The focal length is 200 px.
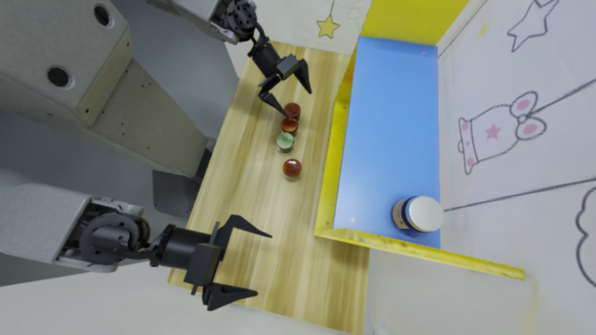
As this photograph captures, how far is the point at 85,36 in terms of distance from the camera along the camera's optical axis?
0.295 meters

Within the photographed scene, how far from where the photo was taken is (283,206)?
26.97 inches

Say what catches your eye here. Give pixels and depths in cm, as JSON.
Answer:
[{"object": "candle jar", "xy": [405, 226], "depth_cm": 35.0}]

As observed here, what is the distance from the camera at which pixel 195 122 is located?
1645 millimetres

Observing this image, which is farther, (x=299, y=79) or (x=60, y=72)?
(x=299, y=79)

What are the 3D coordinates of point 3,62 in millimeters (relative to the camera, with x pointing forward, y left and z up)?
(226, 331, 118)

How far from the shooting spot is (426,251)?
0.799 ft

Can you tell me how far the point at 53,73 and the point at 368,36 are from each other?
2.118 ft

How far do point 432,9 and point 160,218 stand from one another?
1.743 metres

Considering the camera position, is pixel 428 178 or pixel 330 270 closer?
pixel 428 178

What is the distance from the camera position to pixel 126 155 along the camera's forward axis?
0.546m

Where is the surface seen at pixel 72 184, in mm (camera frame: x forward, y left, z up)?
(1491, 1675, -124)

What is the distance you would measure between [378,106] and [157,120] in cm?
56.0

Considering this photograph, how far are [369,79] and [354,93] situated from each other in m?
0.058

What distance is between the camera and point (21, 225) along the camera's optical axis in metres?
0.261

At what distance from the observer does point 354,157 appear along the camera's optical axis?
42.9cm

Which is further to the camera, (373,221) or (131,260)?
(131,260)

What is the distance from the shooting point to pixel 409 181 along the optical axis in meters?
0.411
